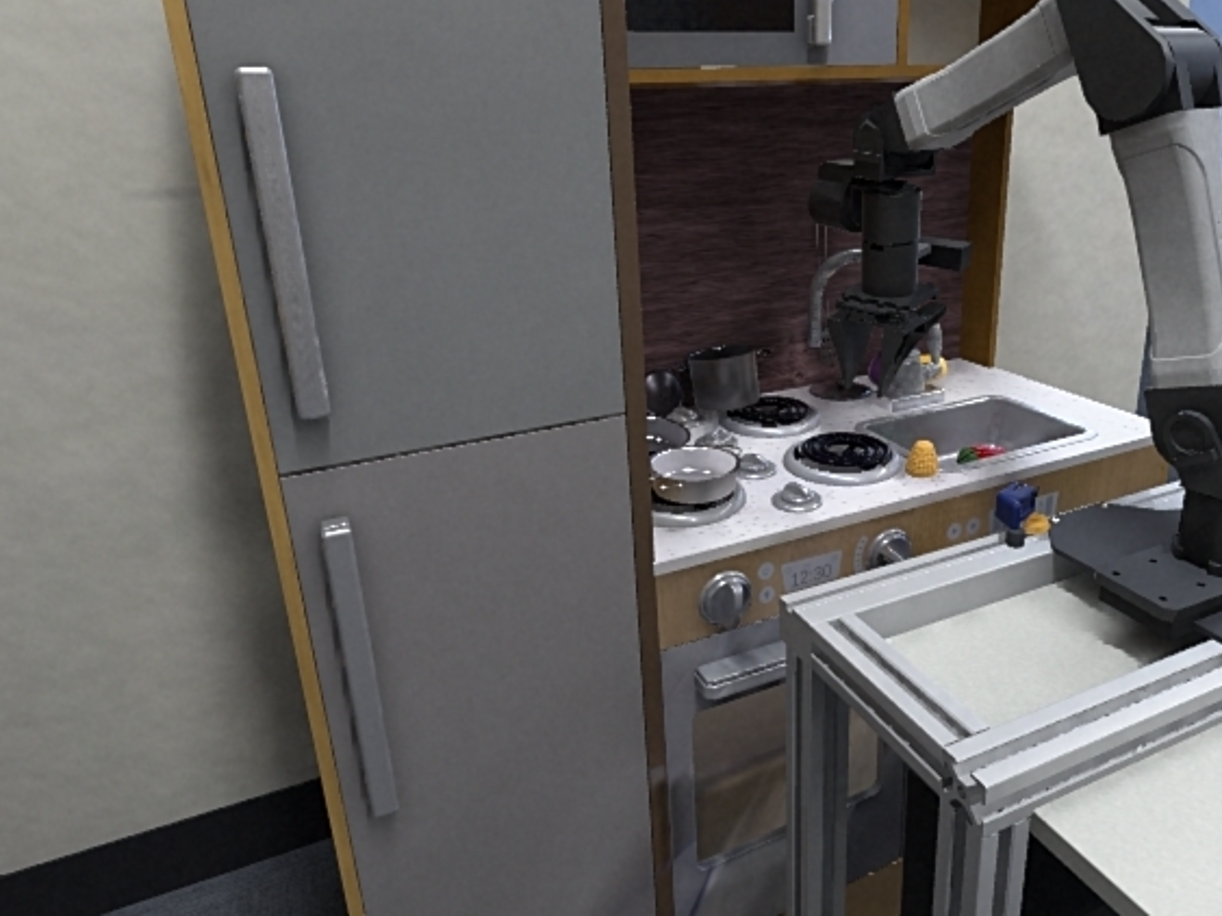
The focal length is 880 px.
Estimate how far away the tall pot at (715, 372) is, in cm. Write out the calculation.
True size ≈ 8.3 cm
Edges: (692, 381), (757, 374)
Size in the image = √((757 − 692)² + (381 − 374)²) = 65 px
Distance = focal length × true size / size in the image = 880 × 8.3 / 65 = 112.4 cm
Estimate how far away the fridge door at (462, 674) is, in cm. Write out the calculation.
True size ≈ 27.1 cm
Edges: (321, 683), (640, 663)
Size in the image = √((640 − 321)² + (683 − 663)²) = 320 px
Distance = focal length × true size / size in the image = 880 × 27.1 / 320 = 74.5 cm
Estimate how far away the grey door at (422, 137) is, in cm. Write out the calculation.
True size ≈ 26.7 cm
Edges: (219, 174), (605, 105)
Size in the image = √((605 − 219)² + (174 − 105)²) = 392 px
Distance = focal length × true size / size in the image = 880 × 26.7 / 392 = 59.9 cm
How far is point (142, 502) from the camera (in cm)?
102.1
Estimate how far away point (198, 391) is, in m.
1.01
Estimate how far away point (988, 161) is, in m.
1.25
